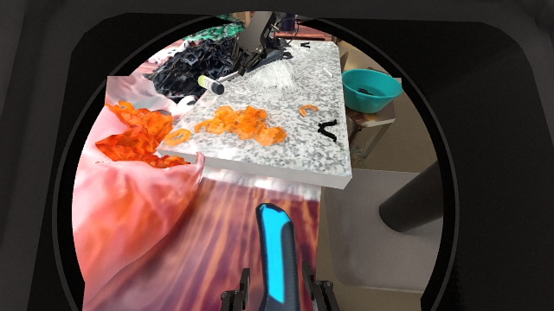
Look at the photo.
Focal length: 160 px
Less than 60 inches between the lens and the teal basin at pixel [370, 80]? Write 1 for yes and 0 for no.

1

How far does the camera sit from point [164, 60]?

18.0 inches

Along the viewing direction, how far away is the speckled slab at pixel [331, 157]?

9.6 inches

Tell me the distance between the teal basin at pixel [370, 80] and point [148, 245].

44.9 inches

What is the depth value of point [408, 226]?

22.8 inches

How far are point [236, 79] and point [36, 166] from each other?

17.9 inches

